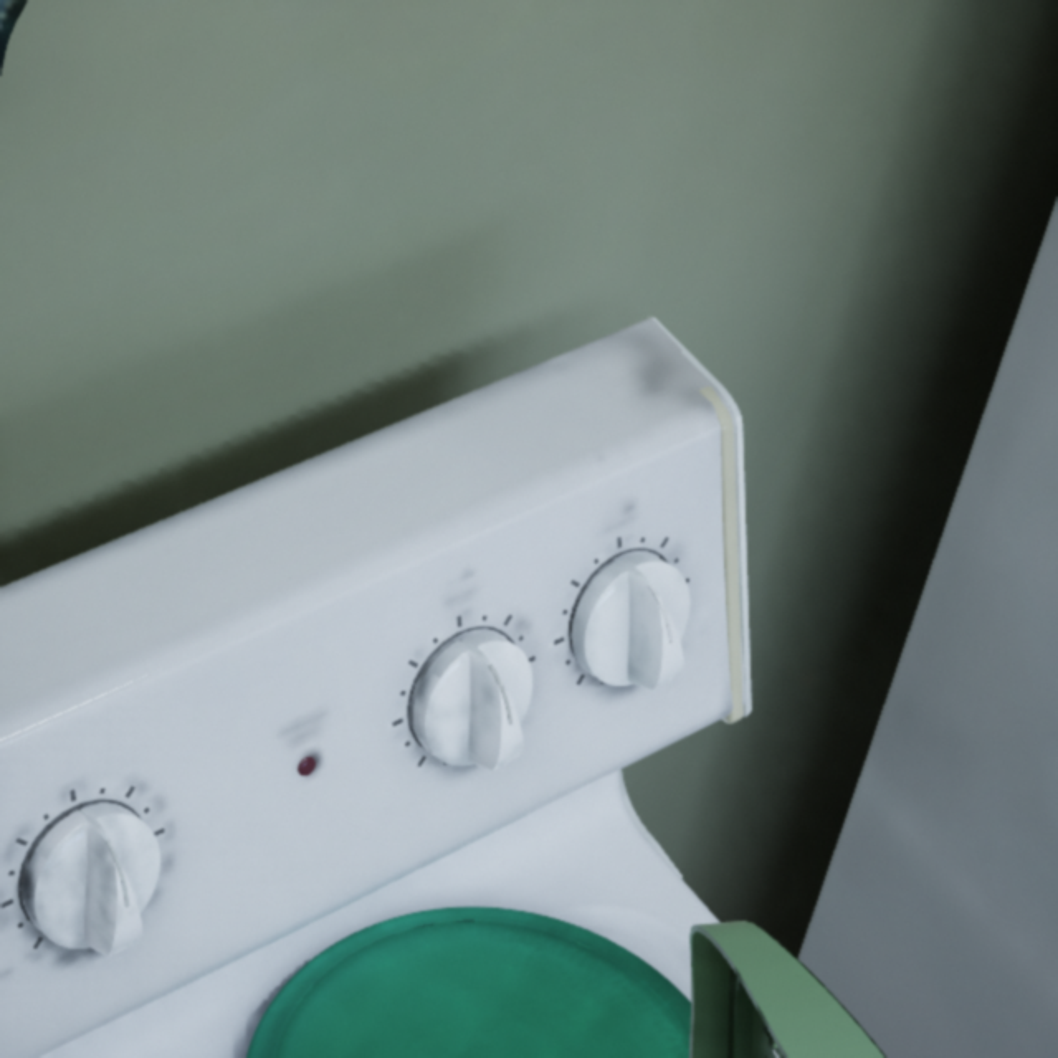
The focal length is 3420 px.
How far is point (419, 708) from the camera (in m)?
1.217
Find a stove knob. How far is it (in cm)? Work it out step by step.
Position in the image: (607, 622)
Edge pixels: (623, 686), (637, 554)
Apparent size = √((637 − 623)² + (686 − 554)²) = 133 px
Real size ≈ 5.1 cm
Depth = focal length × real size ÷ apparent size = 3420 × 5.1 ÷ 133 = 131.1 cm
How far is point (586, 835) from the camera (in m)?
1.422
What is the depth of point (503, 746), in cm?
121.9
